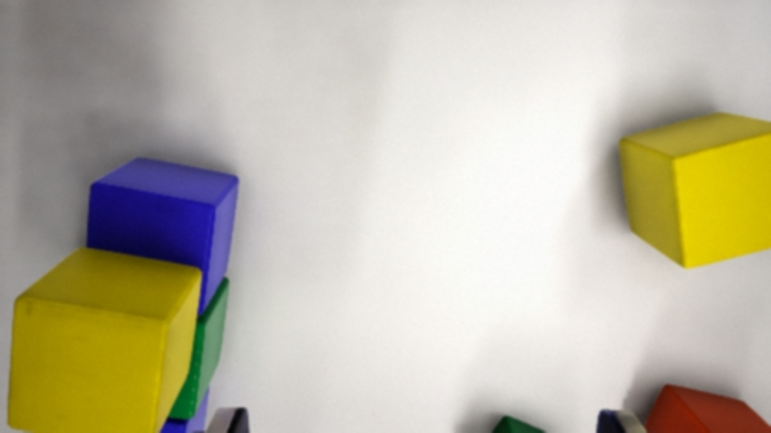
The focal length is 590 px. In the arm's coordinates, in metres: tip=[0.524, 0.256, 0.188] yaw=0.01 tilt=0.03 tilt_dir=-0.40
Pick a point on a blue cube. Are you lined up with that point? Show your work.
Blue cube: pixel (142, 202)
Spot straight below the gripper: (395, 234)
Gap right in the image ~ -0.101 m
Gap up in the image ~ 0.032 m
Image right, in the arm's axes = (cos(yaw), sin(yaw)) = (cos(0.01), sin(0.01)) = (1.000, 0.010)
Image up, in the arm's axes = (-sin(yaw), cos(yaw)) = (-0.010, 1.000)
Move = gap right * image right + gap up * image up = -0.101 * (1.000, 0.010) + 0.032 * (-0.010, 1.000) = (-0.101, 0.031) m
Goal = tip + move = (0.524, 0.256) + (-0.101, 0.031) = (0.423, 0.287) m
Distance to move = sqrt((-0.101)**2 + 0.031**2) = 0.106 m
Lined up (within 0.02 m)? 0.106 >= 0.02, so no
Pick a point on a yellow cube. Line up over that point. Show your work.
Yellow cube: pixel (679, 188)
Spot straight below the gripper: (395, 234)
Gap right in the image ~ 0.111 m
Gap up in the image ~ 0.035 m
Image right, in the arm's axes = (cos(yaw), sin(yaw)) = (cos(0.01), sin(0.01)) = (1.000, 0.010)
Image up, in the arm's axes = (-sin(yaw), cos(yaw)) = (-0.010, 1.000)
Move = gap right * image right + gap up * image up = 0.111 * (1.000, 0.010) + 0.035 * (-0.010, 1.000) = (0.111, 0.036) m
Goal = tip + move = (0.524, 0.256) + (0.111, 0.036) = (0.635, 0.292) m
Distance to move = sqrt(0.111**2 + 0.036**2) = 0.117 m
Lined up already (within 0.02 m)? 0.117 >= 0.02, so no
